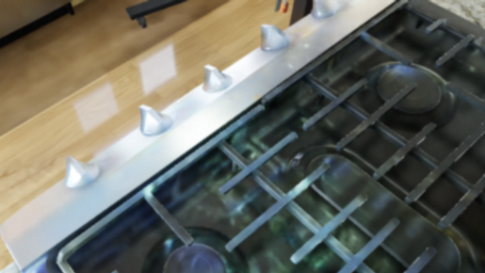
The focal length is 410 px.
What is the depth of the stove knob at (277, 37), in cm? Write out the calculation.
Actual span: about 4.6 cm
Opposite edges: (260, 37), (289, 38)
Span in pixels = sqrt((289 - 260)^2 + (38 - 37)^2) = 29 px
Distance from the camera = focal length * actual span / span in pixels = 410 * 4.6 / 29 = 65.0 cm
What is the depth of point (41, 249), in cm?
47.9
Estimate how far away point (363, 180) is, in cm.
52.9
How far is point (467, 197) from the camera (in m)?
0.479
